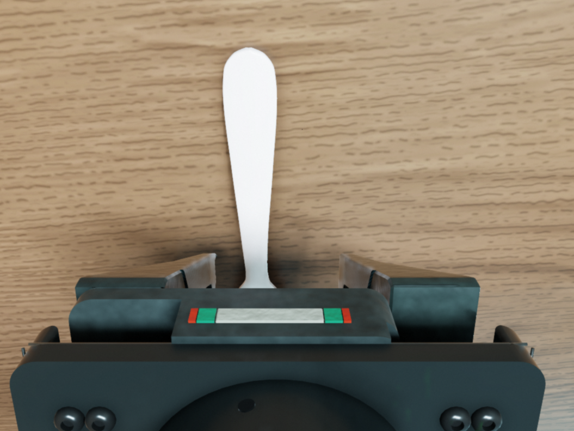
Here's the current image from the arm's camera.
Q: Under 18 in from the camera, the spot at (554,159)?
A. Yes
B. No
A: A
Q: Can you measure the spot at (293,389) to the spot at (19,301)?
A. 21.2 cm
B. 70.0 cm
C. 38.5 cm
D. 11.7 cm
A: A
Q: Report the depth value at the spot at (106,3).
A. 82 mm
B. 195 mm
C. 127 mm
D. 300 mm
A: B
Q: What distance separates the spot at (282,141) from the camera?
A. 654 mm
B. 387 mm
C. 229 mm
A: C
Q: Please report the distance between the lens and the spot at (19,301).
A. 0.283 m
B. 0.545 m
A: A
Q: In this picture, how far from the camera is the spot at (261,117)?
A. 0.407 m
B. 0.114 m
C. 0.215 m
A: C
